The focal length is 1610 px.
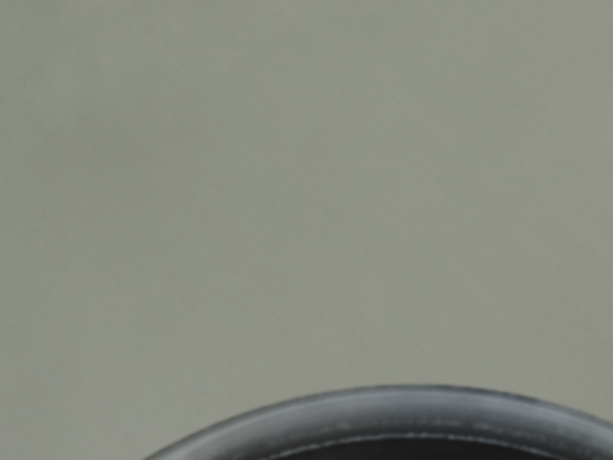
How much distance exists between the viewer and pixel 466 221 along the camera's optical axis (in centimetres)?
48.0

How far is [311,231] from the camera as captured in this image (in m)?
0.48

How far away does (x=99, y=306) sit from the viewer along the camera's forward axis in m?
0.47

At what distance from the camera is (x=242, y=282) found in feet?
1.54

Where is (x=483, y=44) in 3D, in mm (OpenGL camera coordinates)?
(59, 61, -527)

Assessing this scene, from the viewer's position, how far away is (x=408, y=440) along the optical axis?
127 mm

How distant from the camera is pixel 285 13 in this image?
0.54m

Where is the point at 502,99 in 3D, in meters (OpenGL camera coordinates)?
(0.063, 0.042, -0.511)

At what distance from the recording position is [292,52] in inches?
20.87

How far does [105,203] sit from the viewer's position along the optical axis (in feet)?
1.62

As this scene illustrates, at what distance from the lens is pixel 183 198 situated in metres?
0.49
